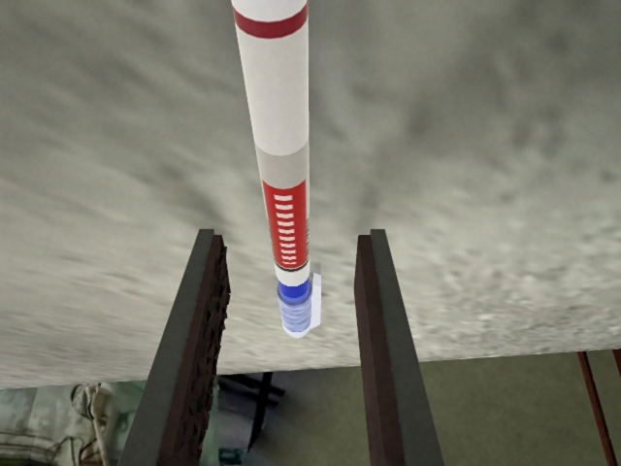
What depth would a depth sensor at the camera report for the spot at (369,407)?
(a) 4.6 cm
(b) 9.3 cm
b
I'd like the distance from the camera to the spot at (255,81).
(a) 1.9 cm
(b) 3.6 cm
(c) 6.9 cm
c
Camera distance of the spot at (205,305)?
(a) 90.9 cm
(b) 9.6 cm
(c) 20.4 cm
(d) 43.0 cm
b
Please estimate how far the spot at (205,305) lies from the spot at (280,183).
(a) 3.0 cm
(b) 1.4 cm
a
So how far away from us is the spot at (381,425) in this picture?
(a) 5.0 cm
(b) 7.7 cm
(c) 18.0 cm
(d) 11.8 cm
b
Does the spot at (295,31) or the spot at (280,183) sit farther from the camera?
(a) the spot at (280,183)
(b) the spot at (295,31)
a
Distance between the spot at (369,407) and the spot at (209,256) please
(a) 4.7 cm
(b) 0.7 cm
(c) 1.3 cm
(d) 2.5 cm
a
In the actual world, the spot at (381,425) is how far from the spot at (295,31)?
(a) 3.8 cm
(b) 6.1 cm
b
